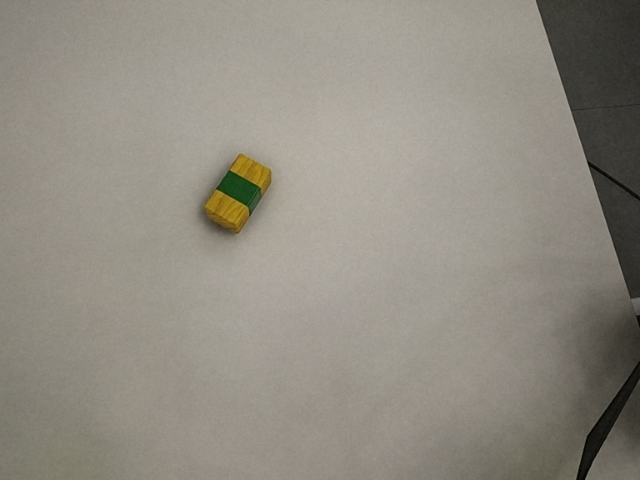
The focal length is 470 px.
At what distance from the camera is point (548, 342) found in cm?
32.7

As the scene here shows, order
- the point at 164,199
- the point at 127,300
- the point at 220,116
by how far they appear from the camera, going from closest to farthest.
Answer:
the point at 127,300, the point at 164,199, the point at 220,116

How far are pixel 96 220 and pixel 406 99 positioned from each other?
24.3cm

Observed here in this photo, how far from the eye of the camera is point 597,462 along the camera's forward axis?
1.013ft

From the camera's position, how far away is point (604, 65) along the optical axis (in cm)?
133.3

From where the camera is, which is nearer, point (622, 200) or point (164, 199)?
point (164, 199)

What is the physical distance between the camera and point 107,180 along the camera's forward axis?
32.7 cm

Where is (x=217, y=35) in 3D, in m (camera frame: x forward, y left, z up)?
(0.367, 0.079, 0.158)

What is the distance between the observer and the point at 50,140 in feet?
1.085

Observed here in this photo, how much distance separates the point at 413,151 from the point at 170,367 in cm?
22.8

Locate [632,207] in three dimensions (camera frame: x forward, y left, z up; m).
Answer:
(1.219, -0.803, 0.083)

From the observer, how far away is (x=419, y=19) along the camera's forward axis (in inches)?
15.34

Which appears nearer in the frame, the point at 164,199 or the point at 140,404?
the point at 140,404

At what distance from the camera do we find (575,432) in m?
0.313

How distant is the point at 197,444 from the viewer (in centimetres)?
28.8

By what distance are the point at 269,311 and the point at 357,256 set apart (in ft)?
0.233

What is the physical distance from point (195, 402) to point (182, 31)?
0.892 ft

